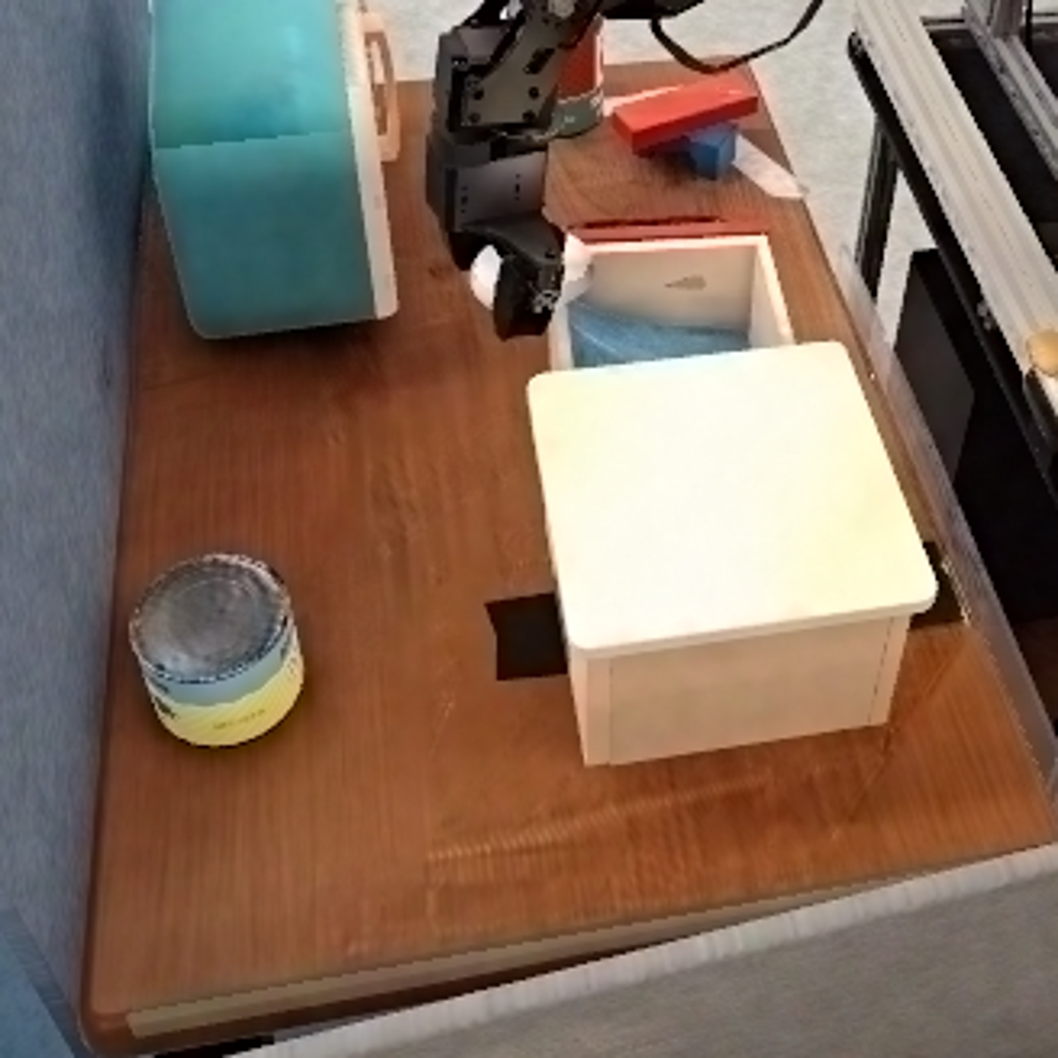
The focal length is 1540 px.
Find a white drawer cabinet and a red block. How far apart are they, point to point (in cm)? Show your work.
White drawer cabinet: at (695, 591), depth ≈ 60.3 cm
Red block: at (691, 108), depth ≈ 93.8 cm
Offset in the image plane ≈ 23.4 cm
Depth offset = 93.8 − 60.3 = 33.5 cm
Distance = √(offset in the image plane² + depth offset²) = √(23.4² + 33.5²) = 40.9 cm
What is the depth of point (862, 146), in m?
2.084
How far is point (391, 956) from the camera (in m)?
0.595
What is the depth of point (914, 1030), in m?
0.621
